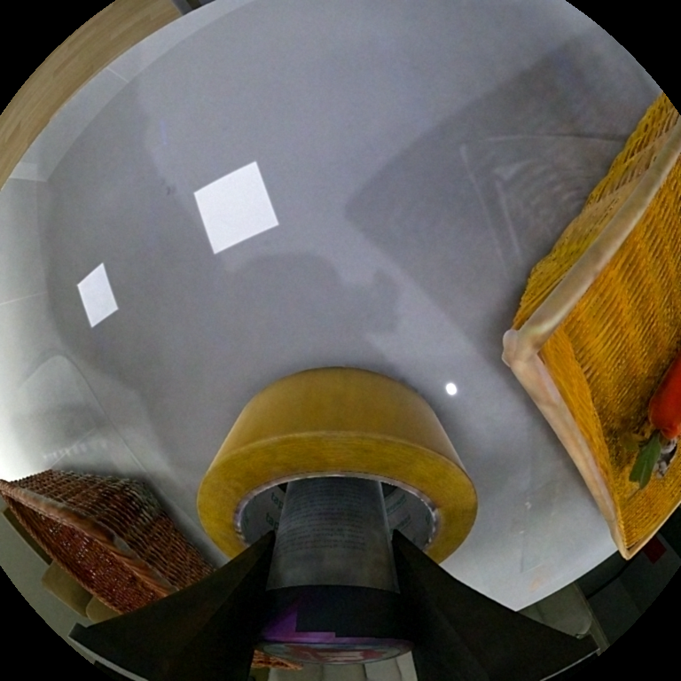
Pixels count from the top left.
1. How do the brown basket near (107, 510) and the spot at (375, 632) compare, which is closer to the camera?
The spot at (375, 632)
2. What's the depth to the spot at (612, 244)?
Approx. 1.5 inches
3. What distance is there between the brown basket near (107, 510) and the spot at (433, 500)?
Approx. 6.7 inches
